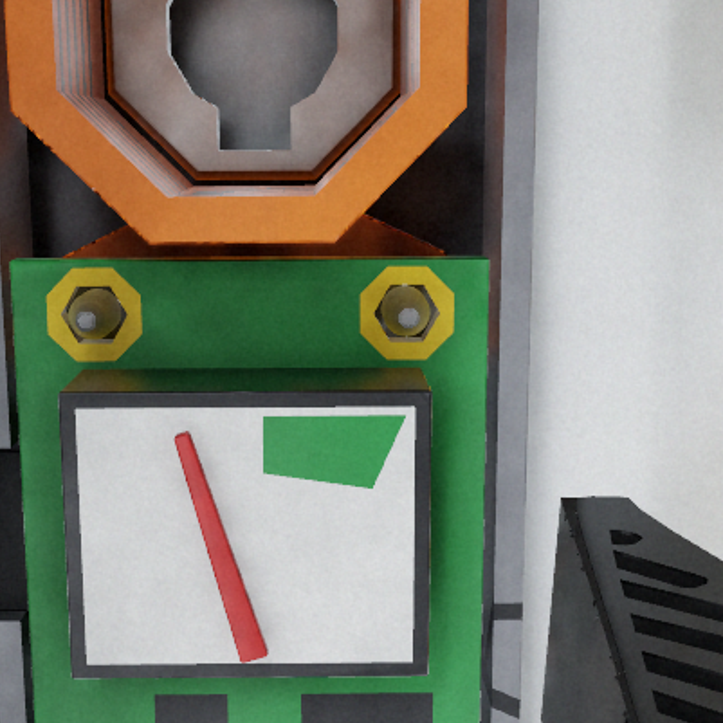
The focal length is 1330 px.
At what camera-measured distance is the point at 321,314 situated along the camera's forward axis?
0.171 meters

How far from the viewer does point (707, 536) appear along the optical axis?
20.4 centimetres

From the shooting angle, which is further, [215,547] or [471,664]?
[471,664]

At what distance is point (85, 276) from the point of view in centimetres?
16.9

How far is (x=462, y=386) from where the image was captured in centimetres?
17.3

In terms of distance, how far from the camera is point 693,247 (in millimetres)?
197

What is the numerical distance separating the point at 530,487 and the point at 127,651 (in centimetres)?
7.0

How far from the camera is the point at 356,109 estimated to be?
0.182 m

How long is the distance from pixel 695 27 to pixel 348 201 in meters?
0.067

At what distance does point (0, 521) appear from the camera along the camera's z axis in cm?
17.9

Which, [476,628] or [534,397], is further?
[534,397]

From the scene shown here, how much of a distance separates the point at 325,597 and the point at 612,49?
8.9 cm

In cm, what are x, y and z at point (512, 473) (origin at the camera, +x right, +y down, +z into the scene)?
(2.0, 1.5, 17.7)

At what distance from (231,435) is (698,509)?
8.3 cm

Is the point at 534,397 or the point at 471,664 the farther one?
the point at 534,397

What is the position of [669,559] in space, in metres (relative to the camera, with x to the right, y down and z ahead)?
(0.026, 0.017, 0.111)

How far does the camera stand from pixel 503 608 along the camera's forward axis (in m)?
0.180
